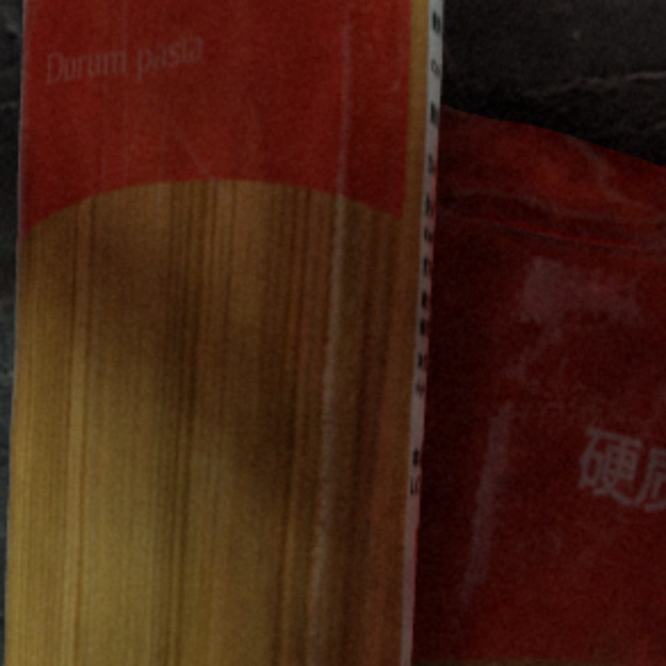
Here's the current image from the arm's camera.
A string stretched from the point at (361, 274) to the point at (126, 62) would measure 2.0 inches.
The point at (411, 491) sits 5.8 inches from the camera.
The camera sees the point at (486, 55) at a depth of 8.3 inches.
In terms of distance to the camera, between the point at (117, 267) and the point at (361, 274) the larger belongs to the point at (117, 267).
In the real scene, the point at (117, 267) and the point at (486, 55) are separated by 3.4 inches, point to point.
